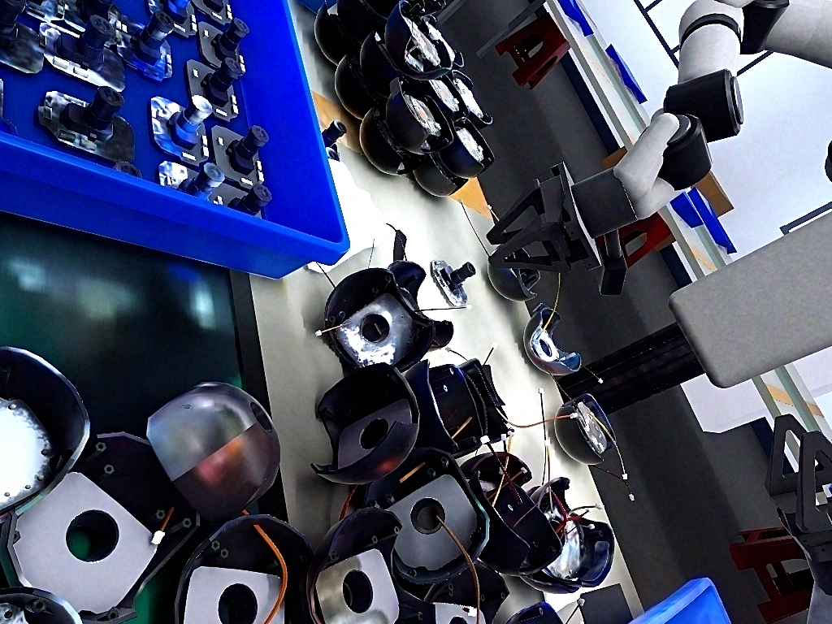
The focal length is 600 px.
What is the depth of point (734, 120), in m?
0.56
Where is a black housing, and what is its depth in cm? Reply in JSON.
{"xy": [541, 357], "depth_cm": 71.0}
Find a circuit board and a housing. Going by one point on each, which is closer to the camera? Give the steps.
Circuit board: at (455, 292), depth ≈ 65.8 cm
Housing: at (238, 457), depth ≈ 30.7 cm
Compare the depths: 30.7 < 65.8
Closer to the camera: housing
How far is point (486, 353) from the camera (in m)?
0.65
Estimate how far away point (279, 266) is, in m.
0.43
